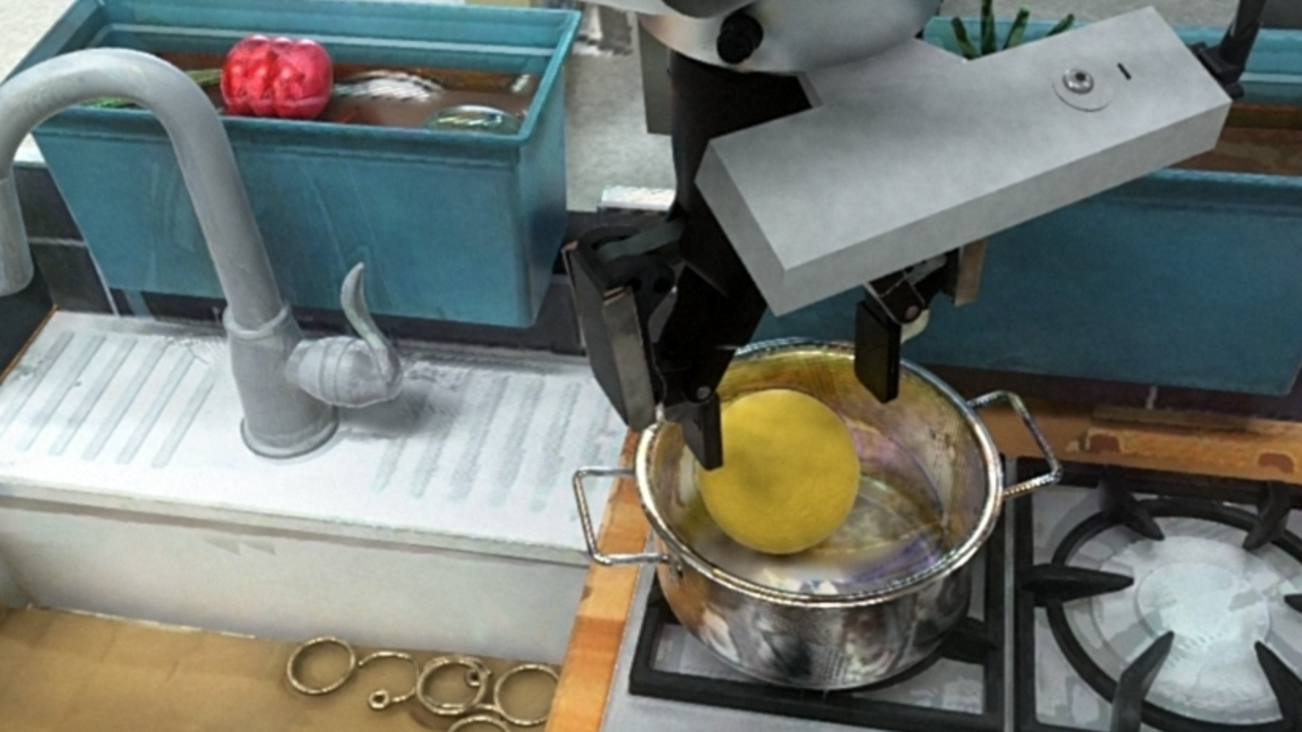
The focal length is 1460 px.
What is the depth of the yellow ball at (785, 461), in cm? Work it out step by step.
Real span ~ 6.1 cm
Edges: (746, 545), (815, 399)
Span in pixels = sqrt((815 - 746)**2 + (545 - 399)**2) = 161 px
Depth = focal length * real span / span in pixels = 1460 * 6.1 / 161 = 55.3 cm
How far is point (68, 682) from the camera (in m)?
0.714
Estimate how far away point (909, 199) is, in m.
0.350
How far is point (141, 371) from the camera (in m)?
0.742
